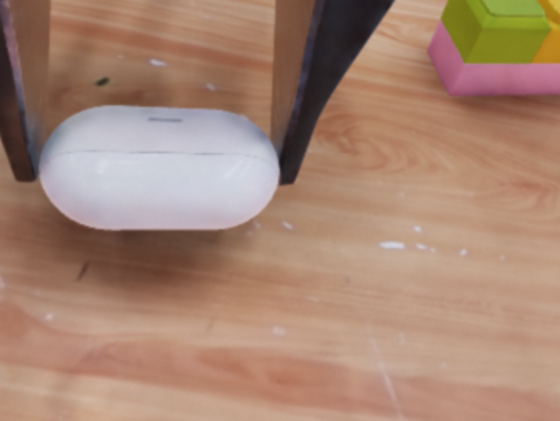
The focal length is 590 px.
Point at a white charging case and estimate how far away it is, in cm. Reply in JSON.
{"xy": [231, 154], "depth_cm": 16.6}
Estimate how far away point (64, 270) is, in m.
0.19
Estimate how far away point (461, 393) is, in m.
0.18
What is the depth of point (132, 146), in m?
0.16
